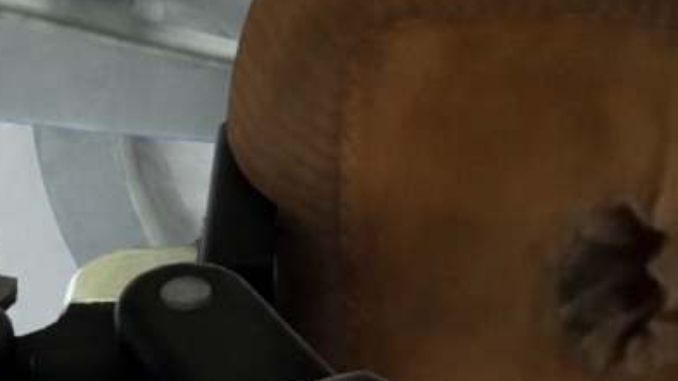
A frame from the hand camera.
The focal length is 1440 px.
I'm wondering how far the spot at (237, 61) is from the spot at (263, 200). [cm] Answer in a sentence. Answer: A straight line from the spot at (263, 200) to the spot at (237, 61) would be 2.0 centimeters long.
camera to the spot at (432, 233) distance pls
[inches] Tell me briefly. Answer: The spot at (432, 233) is at a depth of 5.3 inches.
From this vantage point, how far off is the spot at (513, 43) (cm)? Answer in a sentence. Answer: Relative to the camera, the spot at (513, 43) sits at a depth of 13.2 centimeters.
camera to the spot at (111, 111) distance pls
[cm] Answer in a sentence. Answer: The z-distance from the camera to the spot at (111, 111) is 19.9 centimeters.
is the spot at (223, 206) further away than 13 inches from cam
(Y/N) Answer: N
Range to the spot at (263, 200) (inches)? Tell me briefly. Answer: The spot at (263, 200) sits 5.6 inches from the camera.
